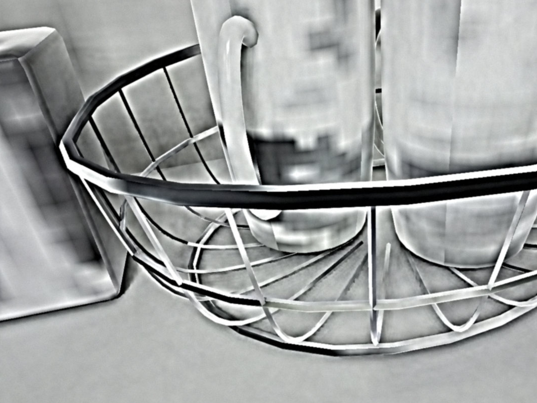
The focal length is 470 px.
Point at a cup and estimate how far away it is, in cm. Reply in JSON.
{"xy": [268, 91], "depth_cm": 20.8}
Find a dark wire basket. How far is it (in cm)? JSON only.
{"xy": [363, 193], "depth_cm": 12.7}
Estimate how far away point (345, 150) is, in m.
0.23
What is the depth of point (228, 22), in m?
0.18
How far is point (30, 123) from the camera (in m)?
0.20
